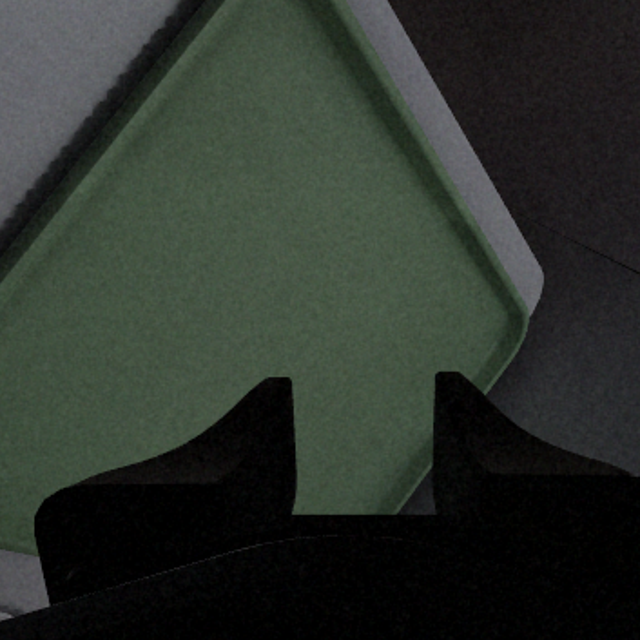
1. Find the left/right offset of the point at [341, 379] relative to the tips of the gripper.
left 2.0 cm
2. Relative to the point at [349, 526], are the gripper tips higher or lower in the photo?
higher
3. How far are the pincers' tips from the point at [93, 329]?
19.4 cm
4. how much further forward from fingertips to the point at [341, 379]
27.5 cm
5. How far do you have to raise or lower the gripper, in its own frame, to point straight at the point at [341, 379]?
down 12.3 cm
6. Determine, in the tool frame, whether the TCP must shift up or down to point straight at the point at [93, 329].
down
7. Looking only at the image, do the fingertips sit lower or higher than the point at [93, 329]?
lower
